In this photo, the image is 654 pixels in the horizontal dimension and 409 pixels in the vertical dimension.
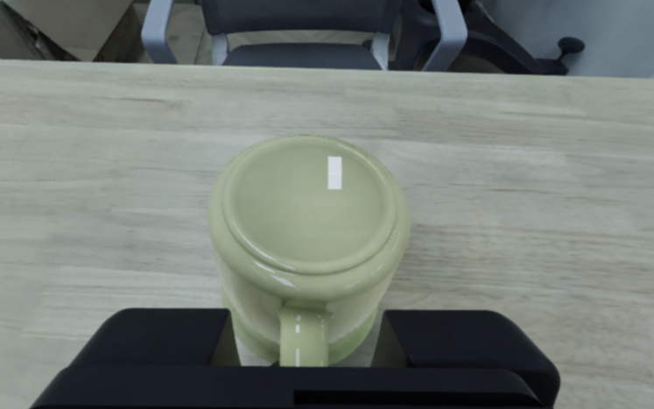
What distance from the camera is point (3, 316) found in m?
0.20

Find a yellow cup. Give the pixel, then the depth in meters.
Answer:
[314,202], 0.121 meters

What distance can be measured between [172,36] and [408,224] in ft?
6.27

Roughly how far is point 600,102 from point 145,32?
2.201 feet

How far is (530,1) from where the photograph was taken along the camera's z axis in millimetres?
1443

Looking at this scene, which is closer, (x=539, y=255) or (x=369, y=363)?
(x=369, y=363)

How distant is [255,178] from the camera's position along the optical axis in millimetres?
125

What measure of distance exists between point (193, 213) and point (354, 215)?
18.7 centimetres

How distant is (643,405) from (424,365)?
0.897ft

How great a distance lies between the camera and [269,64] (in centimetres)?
73.5

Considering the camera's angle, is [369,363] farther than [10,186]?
No

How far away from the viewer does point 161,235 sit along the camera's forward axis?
23.9 cm

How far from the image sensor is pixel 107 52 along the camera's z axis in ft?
4.01

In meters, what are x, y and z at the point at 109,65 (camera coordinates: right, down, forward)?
(-0.291, -0.186, 0.342)

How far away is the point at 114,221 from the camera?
240mm

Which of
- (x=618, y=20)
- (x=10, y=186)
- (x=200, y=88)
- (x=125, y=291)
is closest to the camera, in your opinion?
(x=125, y=291)

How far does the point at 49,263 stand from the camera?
217mm

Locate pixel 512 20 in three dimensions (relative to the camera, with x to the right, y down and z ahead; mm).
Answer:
(899, -931, 1557)
